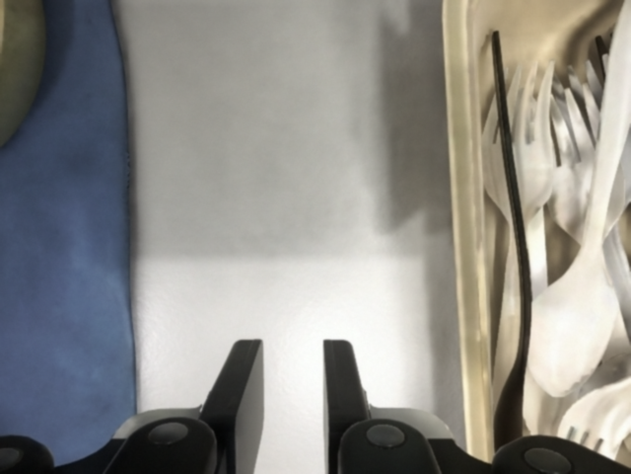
The separation between the fingertips and the white plastic spoon at (x=567, y=349) measures 11.5 cm.
The dark plastic spoon at (x=502, y=432) is located 8.9 cm from the end effector's fingertips.
With respect to the fingers, the spot at pixel (x=40, y=437) is located on the left.
